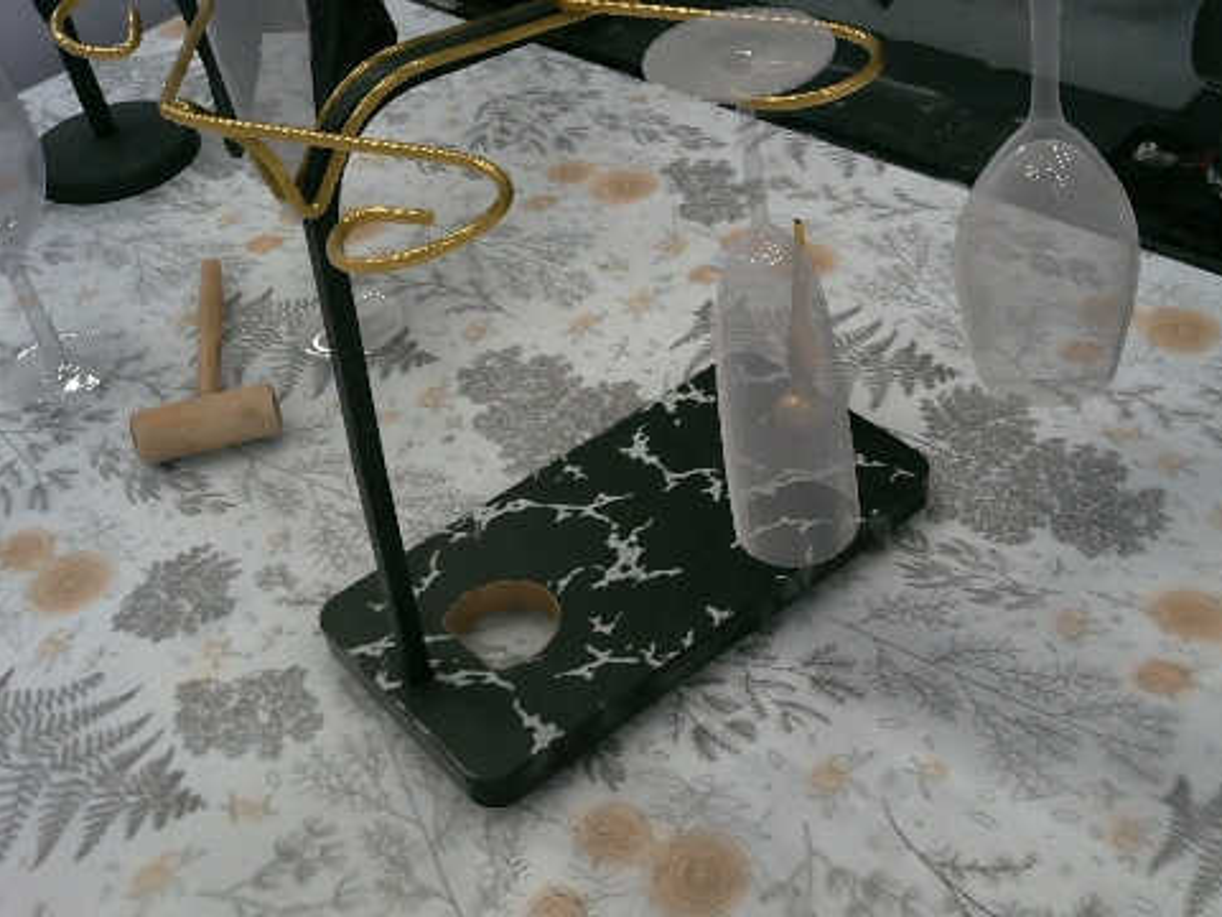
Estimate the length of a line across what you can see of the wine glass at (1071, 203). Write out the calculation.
Real span: about 6.6 cm
Edge pixels: (964, 203), (1130, 203)
Apparent span = 1130 - 964 = 166 px
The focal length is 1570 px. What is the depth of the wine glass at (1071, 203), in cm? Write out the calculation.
Distance from the camera = focal length * real span / apparent span = 1570 * 6.6 / 166 = 62.4 cm
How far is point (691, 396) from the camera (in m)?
0.792
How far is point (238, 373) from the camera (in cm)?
88.0
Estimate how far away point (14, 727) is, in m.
0.696
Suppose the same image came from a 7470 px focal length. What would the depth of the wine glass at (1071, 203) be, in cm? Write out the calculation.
Distance from the camera = focal length * real span / apparent span = 7470 * 6.6 / 166 = 297.0 cm
